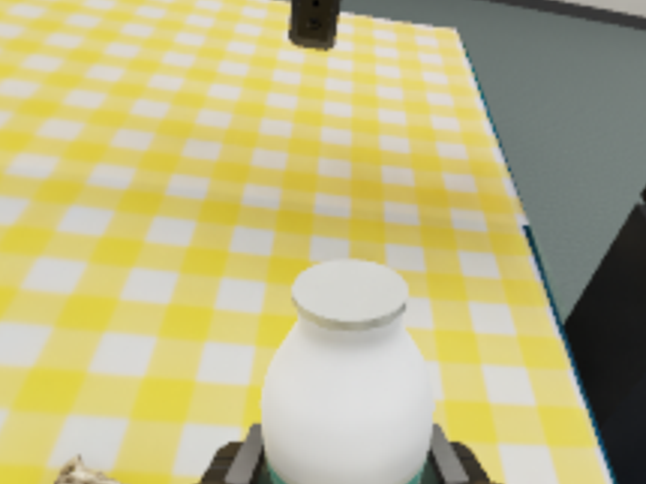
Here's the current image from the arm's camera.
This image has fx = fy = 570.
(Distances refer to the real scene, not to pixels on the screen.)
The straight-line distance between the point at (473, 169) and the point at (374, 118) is 4.6 in.
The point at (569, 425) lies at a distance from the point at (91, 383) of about 10.4 in.
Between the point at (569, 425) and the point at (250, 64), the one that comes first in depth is the point at (569, 425).
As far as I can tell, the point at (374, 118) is 22.5 in from the camera.
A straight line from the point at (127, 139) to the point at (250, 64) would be 7.7 in long.
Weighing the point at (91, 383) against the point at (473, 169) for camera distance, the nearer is the point at (91, 383).
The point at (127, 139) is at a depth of 19.2 in.
